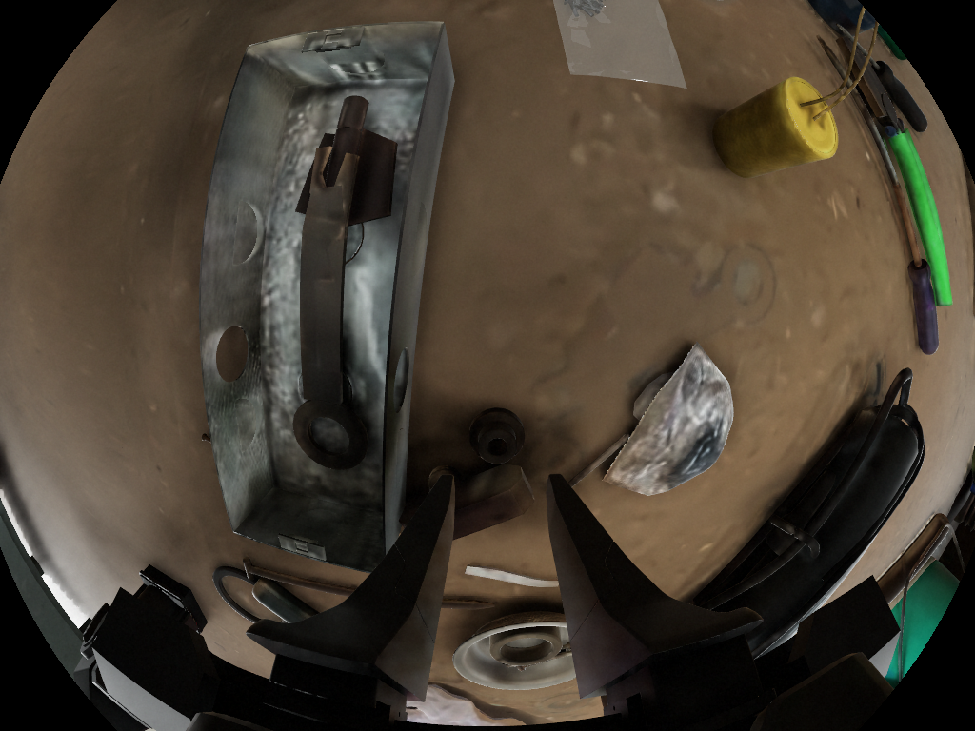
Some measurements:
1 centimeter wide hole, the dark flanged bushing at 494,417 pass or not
No

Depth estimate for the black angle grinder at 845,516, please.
12.9 centimeters

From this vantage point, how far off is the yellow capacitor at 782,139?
8.6 centimeters

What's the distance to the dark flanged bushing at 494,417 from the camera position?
15.4 centimeters

